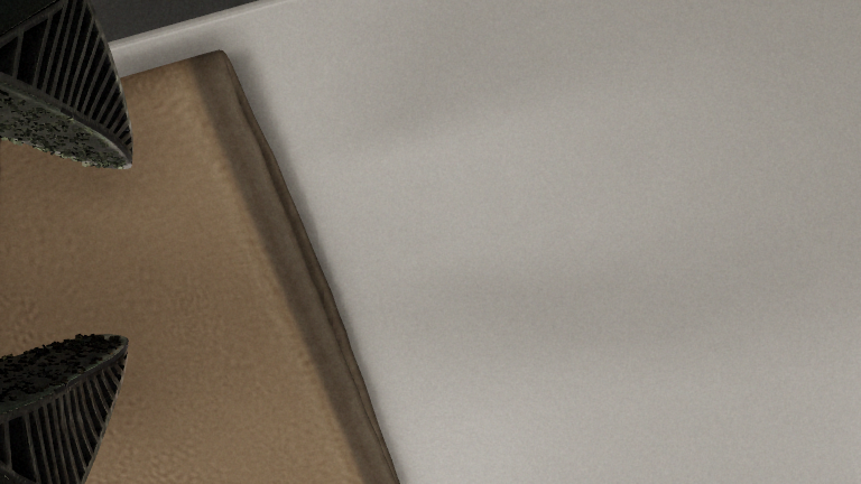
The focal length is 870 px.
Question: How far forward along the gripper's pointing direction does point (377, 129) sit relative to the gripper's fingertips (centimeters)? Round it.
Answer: 4cm

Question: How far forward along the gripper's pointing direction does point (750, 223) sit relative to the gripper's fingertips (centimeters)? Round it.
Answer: 4cm

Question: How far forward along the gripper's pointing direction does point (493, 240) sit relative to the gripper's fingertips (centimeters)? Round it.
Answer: 5cm

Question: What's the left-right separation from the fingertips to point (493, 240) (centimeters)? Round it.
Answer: Right by 9cm

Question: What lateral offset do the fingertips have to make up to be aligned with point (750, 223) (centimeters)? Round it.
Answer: Right by 15cm

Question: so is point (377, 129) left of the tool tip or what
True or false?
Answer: False

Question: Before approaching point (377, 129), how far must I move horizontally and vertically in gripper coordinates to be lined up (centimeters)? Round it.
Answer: Right by 6cm, up by 3cm

